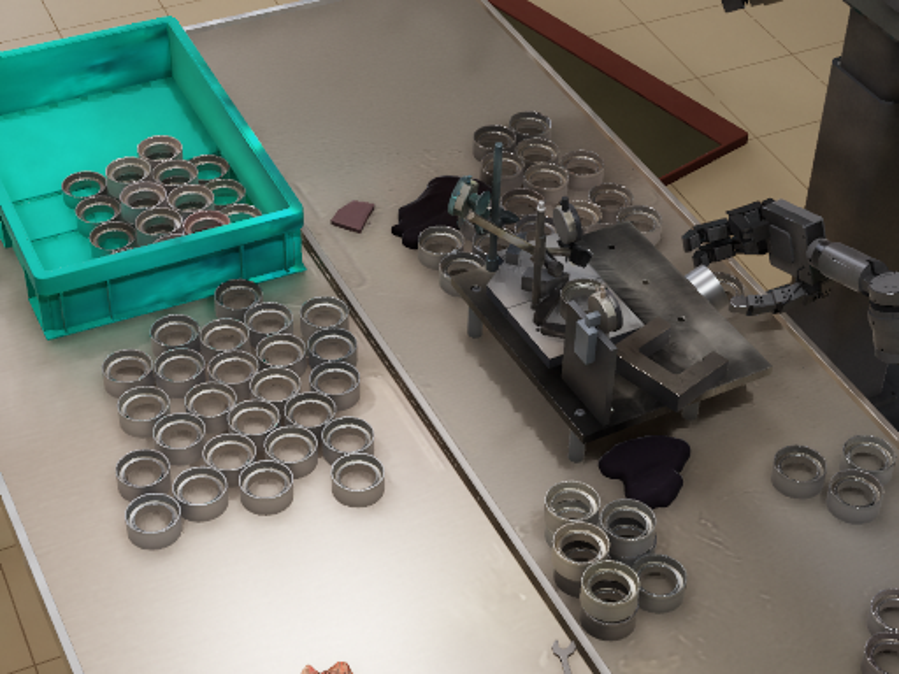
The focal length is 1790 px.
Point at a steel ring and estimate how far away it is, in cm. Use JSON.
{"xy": [178, 325], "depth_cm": 257.0}
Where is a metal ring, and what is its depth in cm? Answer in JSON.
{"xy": [316, 376], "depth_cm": 249.4}
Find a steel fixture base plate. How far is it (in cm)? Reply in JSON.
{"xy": [541, 271], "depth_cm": 244.9}
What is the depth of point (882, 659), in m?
2.164
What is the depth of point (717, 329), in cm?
249.2
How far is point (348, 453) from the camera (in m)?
2.365
